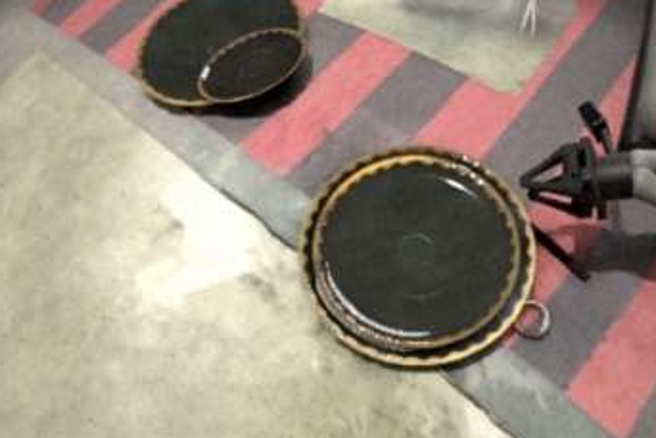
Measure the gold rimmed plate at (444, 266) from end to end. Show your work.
Physical size ≈ 30.1 cm
Opposite edges: (313, 251), (519, 251)
Apparent size = 519 - 313 = 206 px
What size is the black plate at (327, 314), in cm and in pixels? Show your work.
Physical size ≈ 34.4 cm
Opposite edges: (299, 254), (535, 254)
Apparent size = 535 - 299 = 236 px
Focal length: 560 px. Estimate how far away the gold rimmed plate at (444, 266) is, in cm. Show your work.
Depth = focal length * physical size / apparent size = 560 * 30.1 / 206 = 81.8 cm
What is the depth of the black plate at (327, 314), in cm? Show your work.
Depth = focal length * physical size / apparent size = 560 * 34.4 / 236 = 81.6 cm
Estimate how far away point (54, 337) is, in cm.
88.6
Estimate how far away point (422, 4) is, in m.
0.961
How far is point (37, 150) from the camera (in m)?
1.046
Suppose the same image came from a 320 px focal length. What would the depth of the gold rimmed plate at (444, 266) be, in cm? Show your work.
Depth = focal length * physical size / apparent size = 320 * 30.1 / 206 = 46.8 cm
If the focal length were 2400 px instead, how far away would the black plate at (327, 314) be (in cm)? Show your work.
Depth = focal length * physical size / apparent size = 2400 * 34.4 / 236 = 349.8 cm
